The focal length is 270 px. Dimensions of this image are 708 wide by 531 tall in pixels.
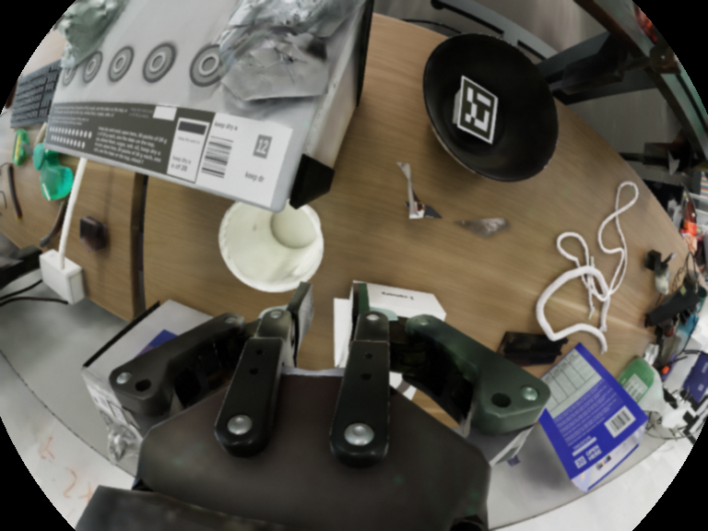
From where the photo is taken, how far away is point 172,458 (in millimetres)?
37

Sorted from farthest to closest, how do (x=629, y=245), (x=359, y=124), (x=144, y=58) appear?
(x=629, y=245) > (x=359, y=124) > (x=144, y=58)

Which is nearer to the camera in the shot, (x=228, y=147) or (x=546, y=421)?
(x=228, y=147)

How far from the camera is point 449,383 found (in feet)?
0.259

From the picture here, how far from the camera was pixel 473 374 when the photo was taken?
6.9cm

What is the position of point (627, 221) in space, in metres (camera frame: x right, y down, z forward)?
(0.526, -0.084, 0.310)

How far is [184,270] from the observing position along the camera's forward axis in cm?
33.4

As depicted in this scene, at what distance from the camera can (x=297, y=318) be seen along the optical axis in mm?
109

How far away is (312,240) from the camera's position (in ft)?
1.031

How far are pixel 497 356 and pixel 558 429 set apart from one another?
1.501 feet

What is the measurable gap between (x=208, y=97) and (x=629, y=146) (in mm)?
1791

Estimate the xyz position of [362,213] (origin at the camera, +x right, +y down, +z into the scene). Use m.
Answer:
(0.010, -0.062, 0.313)

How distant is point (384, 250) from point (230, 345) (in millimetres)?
256

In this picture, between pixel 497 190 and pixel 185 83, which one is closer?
pixel 185 83

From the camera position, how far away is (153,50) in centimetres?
7.8

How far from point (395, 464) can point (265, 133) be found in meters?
0.119

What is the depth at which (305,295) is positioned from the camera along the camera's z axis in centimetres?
12.4
